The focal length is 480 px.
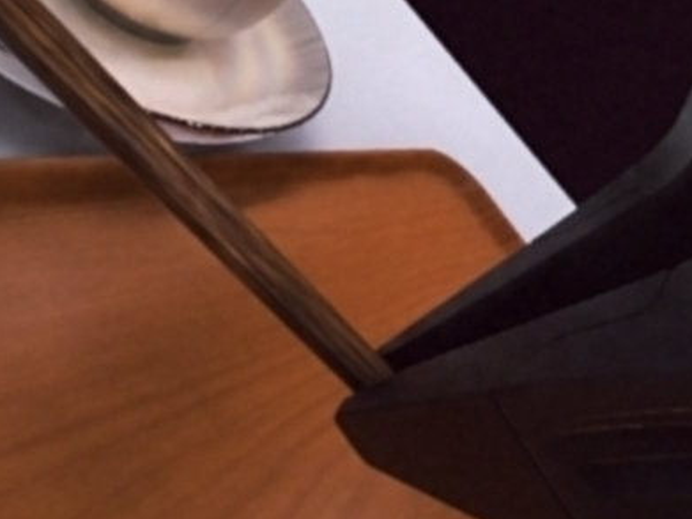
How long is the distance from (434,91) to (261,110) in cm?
22.7

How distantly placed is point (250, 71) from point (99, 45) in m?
0.068

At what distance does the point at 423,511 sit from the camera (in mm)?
149

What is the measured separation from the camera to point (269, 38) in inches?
9.00

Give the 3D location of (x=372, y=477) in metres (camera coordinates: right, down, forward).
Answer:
(0.006, 0.062, 0.143)

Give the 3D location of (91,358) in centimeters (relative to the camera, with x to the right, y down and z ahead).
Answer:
(-6.1, 2.3, 10.7)

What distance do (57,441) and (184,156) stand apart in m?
0.066

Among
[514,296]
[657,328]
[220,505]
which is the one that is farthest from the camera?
[220,505]

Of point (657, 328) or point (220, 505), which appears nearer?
point (657, 328)

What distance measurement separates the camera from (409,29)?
43.7 cm

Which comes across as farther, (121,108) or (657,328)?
(121,108)

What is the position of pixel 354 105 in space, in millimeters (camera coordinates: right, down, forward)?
(3, -89, 281)

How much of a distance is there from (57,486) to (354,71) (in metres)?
0.280

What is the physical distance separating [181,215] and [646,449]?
0.064 m

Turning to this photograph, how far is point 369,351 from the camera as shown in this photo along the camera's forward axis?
0.271ft

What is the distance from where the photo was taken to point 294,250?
0.574 ft

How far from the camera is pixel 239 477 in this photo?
0.383 feet

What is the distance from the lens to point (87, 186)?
4.95 inches

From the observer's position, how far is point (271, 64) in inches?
8.64

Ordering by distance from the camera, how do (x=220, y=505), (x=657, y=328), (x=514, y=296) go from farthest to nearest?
(x=220, y=505), (x=514, y=296), (x=657, y=328)

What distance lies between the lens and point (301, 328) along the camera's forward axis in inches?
3.03

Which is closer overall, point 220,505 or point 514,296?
point 514,296

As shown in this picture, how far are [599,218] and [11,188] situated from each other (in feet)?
0.406
